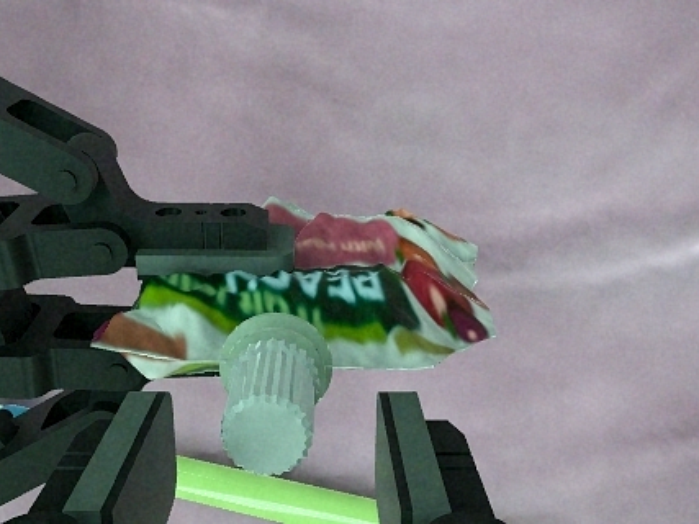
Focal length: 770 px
**Question:** The spot at (442, 367) is how far from the camera (cm)?
**Answer:** Approximately 31.3cm.

**Question:** Pick the farther one: the spot at (462, 372) or the spot at (637, 121).
**Answer:** The spot at (462, 372) sits farther back.

**Question:** I need to know: is the spot at (256, 487) nearer the camera than the spot at (514, 112) is?
**Answer:** No

**Question:** What is the distance between the camera and the spot at (308, 501) (cm)?
**Answer:** It's roughly 33.0cm from the lens.

**Question:** Depth reading at the spot at (136, 149) (cm)?
**Answer:** Approximately 33.1cm.

**Question:** how far the spot at (308, 501) from the spot at (637, 121)
Measure in cm.
**Answer:** Looks like 20.1cm.

